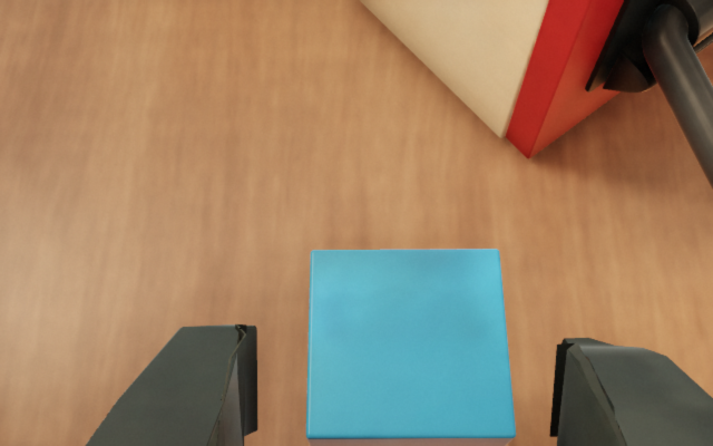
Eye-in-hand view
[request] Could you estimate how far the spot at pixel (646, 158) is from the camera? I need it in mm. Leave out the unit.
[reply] 191
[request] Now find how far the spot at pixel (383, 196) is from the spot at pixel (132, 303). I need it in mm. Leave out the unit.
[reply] 65
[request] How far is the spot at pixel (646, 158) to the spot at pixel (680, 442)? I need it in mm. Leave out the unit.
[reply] 115
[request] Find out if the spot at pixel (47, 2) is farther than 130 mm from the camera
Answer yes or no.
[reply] yes
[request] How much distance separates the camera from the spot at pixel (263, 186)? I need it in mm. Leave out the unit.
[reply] 188
